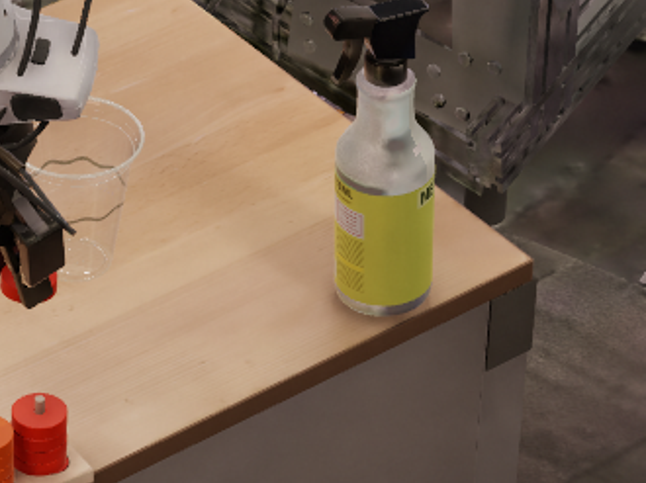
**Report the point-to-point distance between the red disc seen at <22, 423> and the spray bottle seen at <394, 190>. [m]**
around 0.31 meters

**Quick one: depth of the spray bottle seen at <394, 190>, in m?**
around 3.05 meters

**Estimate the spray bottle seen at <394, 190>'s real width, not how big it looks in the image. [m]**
around 0.07 meters

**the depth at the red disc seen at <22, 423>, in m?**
around 2.95 meters

